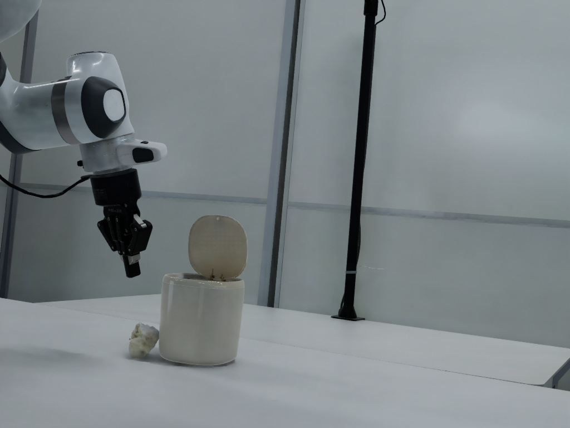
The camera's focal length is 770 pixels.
Operator: Depth reading at the cream bin located at <201, 333>?
Robot: Approx. 1.24 m.
Operator: Please estimate how far the cream bin located at <201, 333> lies from the spot at pixel <347, 401>.
Robot: Approx. 0.28 m.
Operator: What is the distance between the camera and the spot at pixel <376, 398>?
Robot: Approx. 1.12 m.
Operator: Say whether the spot at pixel <476, 218> sits closer to the lens than the spot at pixel <122, 238> does.
Robot: No.
Operator: Which has the larger distance to the camera, the spot at pixel <347, 401> or the spot at pixel <402, 374>?
Robot: The spot at pixel <402, 374>.
Operator: Going by depth from the camera, is the spot at pixel <147, 301> the nearer one relative to the spot at pixel <44, 104>?
Robot: No.
